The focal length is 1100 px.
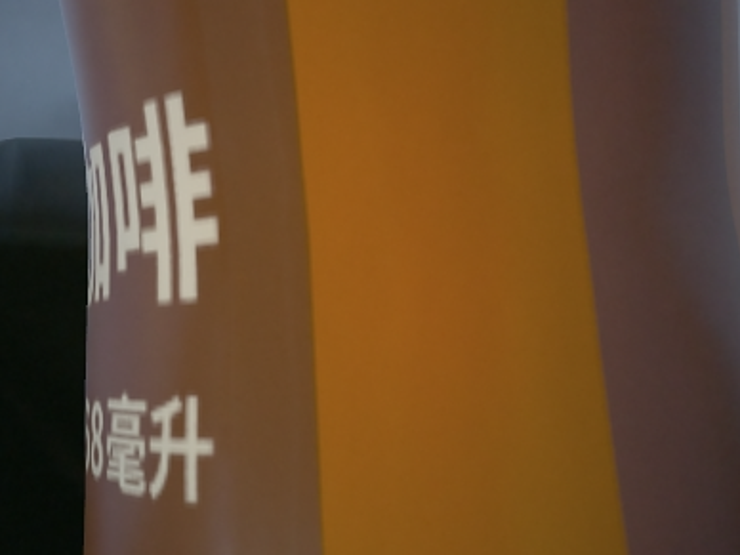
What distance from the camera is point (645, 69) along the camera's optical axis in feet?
0.196

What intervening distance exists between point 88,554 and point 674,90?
4.5 centimetres

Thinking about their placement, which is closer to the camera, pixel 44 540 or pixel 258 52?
pixel 258 52

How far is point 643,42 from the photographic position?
6.0 cm

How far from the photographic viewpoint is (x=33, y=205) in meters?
0.240

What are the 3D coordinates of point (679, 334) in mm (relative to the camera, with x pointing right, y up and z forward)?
(17, -3, 59)

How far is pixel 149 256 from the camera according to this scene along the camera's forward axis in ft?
0.210

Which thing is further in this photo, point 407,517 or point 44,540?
point 44,540

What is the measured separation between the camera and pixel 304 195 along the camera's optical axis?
0.189ft

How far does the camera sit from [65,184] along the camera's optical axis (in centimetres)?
24.1

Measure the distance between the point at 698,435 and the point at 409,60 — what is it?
25 mm

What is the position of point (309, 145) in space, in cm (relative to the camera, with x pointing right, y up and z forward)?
(-0.3, 0.7, 5.8)

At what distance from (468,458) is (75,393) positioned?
0.238m

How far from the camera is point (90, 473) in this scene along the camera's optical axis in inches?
2.77

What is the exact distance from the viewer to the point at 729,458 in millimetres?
60

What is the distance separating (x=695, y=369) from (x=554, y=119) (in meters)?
0.016

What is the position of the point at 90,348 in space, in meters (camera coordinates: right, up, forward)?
(-0.018, -0.004, 0.071)

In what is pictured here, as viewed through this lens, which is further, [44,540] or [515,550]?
[44,540]

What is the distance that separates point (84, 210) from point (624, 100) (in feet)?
0.623

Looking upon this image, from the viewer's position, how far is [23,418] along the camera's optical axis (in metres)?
0.279
